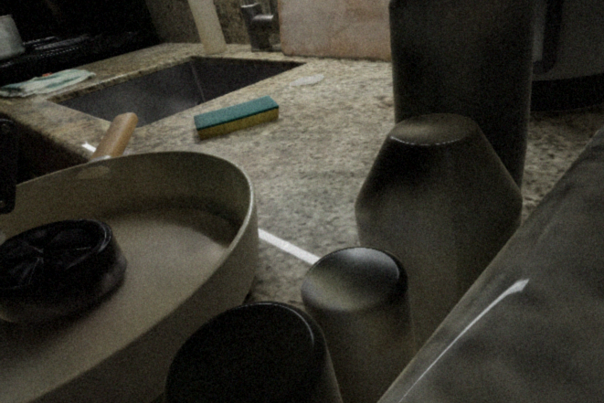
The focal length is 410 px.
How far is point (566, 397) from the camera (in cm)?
6.7
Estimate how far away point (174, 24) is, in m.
1.398
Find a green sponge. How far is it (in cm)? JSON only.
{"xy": [263, 112], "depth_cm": 57.1}
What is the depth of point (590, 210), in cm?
10.7
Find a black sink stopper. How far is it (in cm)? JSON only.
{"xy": [67, 256], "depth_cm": 28.7}
